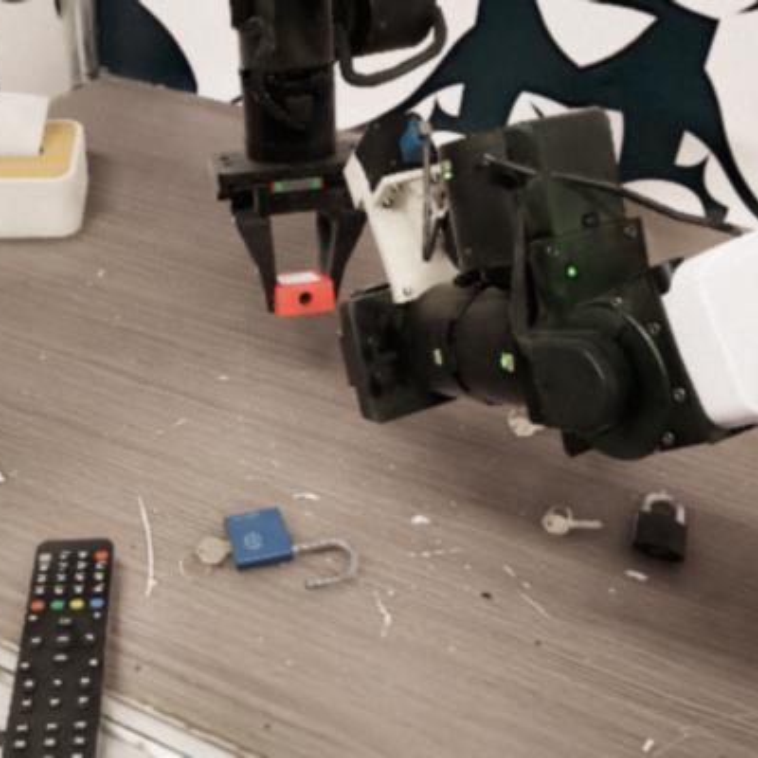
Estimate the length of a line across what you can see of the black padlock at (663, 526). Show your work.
True span ≈ 3.3 cm
Edges: (635, 522), (687, 531)
Span in the image = √((687 - 635)² + (531 - 522)²) = 53 px
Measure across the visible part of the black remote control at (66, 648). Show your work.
True span ≈ 4.7 cm
Edges: (18, 645), (105, 652)
Span in the image = √((105 - 18)² + (652 - 645)²) = 87 px
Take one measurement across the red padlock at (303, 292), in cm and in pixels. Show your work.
True span ≈ 3.9 cm
Edges: (274, 296), (333, 289)
Span in the image = √((333 - 274)² + (296 - 289)²) = 59 px
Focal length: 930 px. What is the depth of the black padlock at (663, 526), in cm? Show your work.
Distance = focal length · true span / span in the image = 930 · 3.3 / 53 = 57.9 cm
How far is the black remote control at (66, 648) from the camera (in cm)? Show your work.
Distance = focal length · true span / span in the image = 930 · 4.7 / 87 = 50.2 cm
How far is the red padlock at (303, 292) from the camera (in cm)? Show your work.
Distance = focal length · true span / span in the image = 930 · 3.9 / 59 = 61.5 cm
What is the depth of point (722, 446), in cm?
67.6
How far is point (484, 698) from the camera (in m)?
0.51
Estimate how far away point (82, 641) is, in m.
0.50
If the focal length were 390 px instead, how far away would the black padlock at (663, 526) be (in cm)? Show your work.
Distance = focal length · true span / span in the image = 390 · 3.3 / 53 = 24.3 cm
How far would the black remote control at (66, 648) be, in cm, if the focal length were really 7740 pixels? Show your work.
Distance = focal length · true span / span in the image = 7740 · 4.7 / 87 = 418.1 cm
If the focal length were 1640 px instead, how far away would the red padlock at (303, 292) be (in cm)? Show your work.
Distance = focal length · true span / span in the image = 1640 · 3.9 / 59 = 108.4 cm
